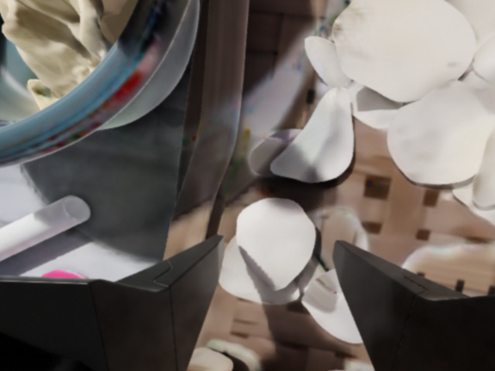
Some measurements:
What is the depth value of the white rolling pin at pixel (26, 231)? Use cm. Leave out the unit.
15.0
What is the depth value of the thin white disc at pixel (287, 250)? Use cm. Leave out the unit.
11.8
How wide must the gripper open to fit around the thin white disc at pixel (287, 250)? Use cm. Leave out the unit.
4.5
